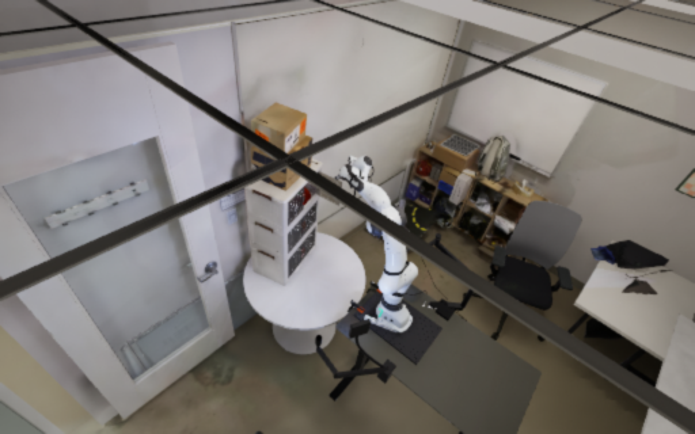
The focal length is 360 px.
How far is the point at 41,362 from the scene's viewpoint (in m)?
1.903

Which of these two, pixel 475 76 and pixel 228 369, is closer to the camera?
pixel 475 76

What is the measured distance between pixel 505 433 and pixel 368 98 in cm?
242.4

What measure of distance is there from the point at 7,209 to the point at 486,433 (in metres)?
2.313

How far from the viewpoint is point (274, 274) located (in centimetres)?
262.8

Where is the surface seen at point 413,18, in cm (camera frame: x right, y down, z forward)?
(51.3, -154.9, 283.8)

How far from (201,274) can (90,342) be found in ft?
2.200

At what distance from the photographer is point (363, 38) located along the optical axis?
253.8cm

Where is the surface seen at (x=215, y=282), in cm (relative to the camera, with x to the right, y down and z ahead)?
(-91.7, 45.6, 252.5)

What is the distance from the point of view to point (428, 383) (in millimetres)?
1981

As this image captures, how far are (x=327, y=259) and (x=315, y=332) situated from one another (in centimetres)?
74.3

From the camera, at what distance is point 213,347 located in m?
2.946

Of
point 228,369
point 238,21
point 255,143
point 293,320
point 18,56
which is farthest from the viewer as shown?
point 228,369

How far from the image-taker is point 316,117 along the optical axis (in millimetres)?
2616

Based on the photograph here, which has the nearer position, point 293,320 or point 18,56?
point 18,56

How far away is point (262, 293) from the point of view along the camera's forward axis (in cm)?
260.3

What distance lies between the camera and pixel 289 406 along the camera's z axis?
9.008 ft
